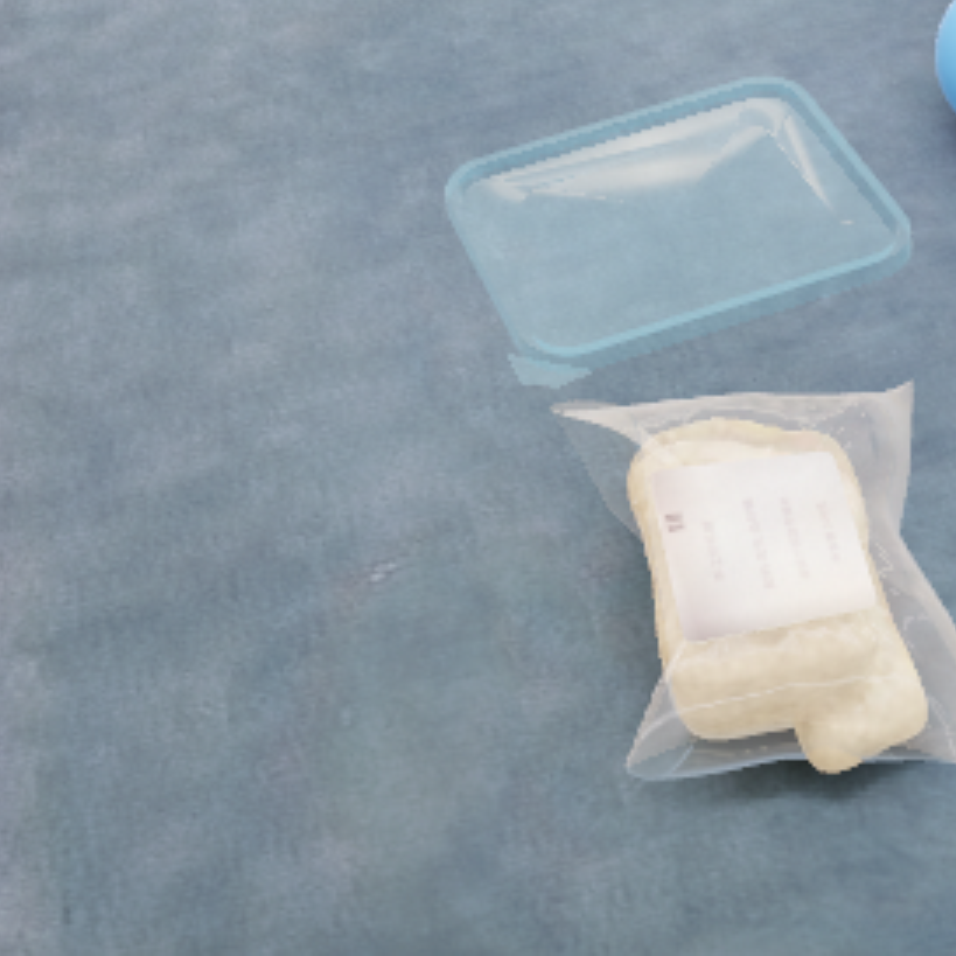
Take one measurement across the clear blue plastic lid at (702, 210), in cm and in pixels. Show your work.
True span ~ 14.3 cm
Edges: (483, 284), (860, 157)
Span in pixels = sqrt((860 - 483)**2 + (284 - 157)**2) = 398 px
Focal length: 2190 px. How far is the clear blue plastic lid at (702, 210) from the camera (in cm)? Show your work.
Distance = focal length * true span / span in pixels = 2190 * 14.3 / 398 = 78.7 cm
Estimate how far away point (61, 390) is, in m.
0.733
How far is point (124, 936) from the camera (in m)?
0.576
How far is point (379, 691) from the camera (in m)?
0.628
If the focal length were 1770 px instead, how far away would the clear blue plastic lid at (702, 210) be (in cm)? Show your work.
Distance = focal length * true span / span in pixels = 1770 * 14.3 / 398 = 63.6 cm
